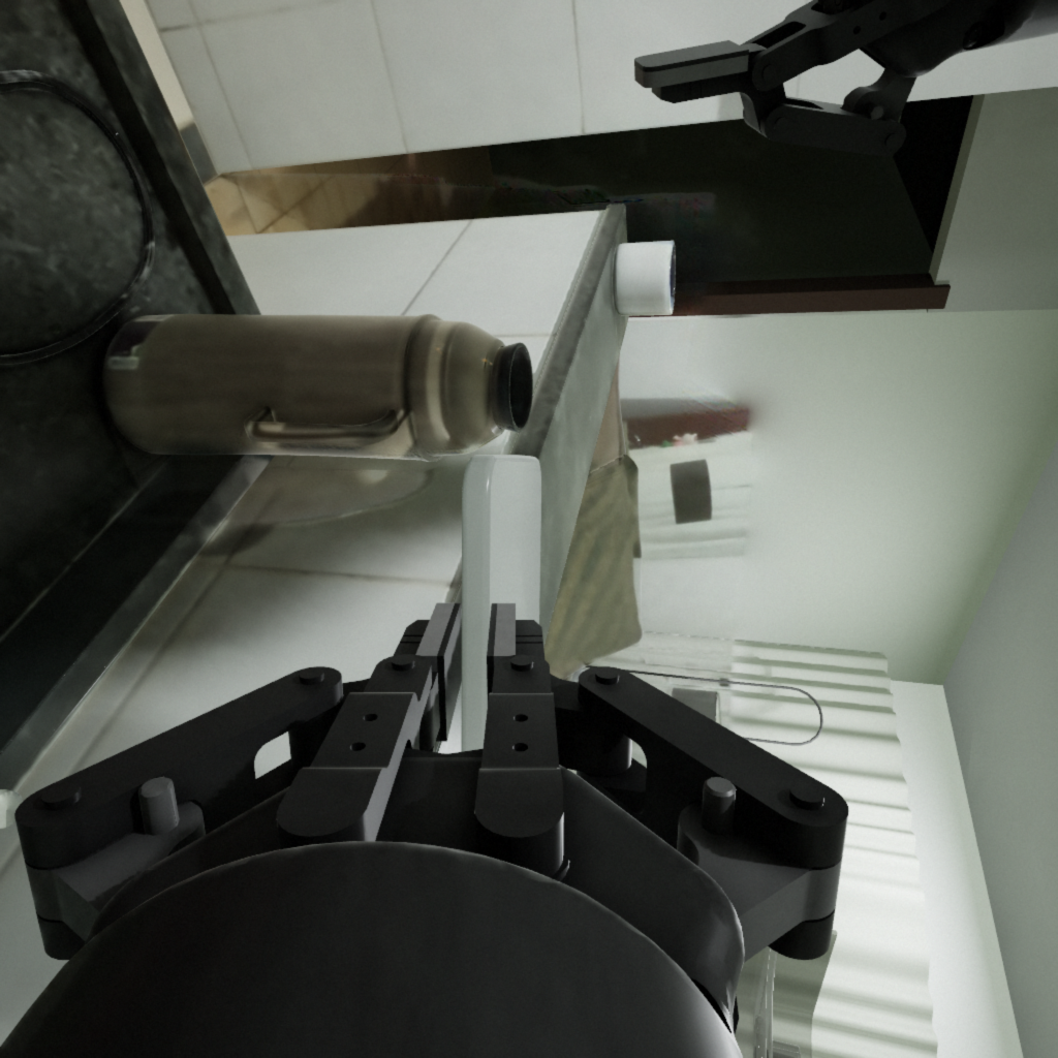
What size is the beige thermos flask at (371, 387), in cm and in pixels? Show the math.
Real span ≈ 30.4 cm
Endpoints: (103, 387), (532, 387)
Span in pixels = 532 − 103 = 429 px
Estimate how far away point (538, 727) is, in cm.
11.7
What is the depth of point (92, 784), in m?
0.110
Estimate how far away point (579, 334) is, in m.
0.642
